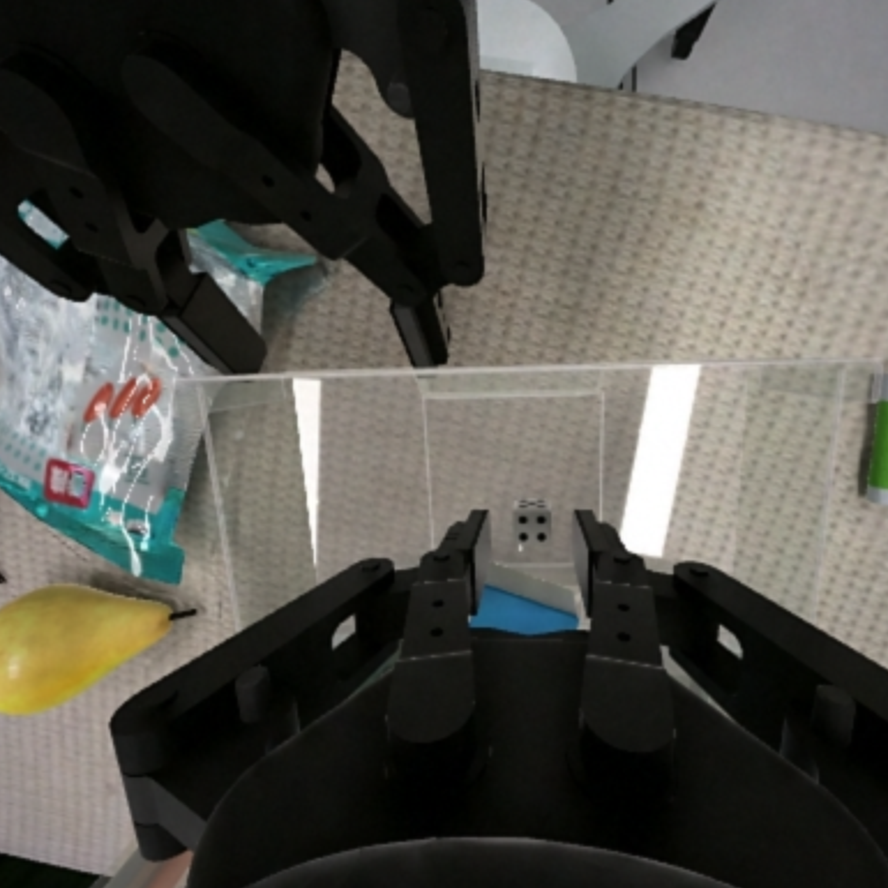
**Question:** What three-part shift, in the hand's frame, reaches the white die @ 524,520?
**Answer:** 3 mm to the left; 3 mm up; 12 mm forward

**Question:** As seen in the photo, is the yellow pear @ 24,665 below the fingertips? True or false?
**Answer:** true

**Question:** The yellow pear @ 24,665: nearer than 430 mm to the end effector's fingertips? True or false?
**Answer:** true

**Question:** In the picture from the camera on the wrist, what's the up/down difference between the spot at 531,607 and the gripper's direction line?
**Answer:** 32 mm down

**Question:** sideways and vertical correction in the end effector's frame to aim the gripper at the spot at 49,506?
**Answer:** 283 mm to the left; 17 mm down

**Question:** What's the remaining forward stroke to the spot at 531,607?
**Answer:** about 6 mm

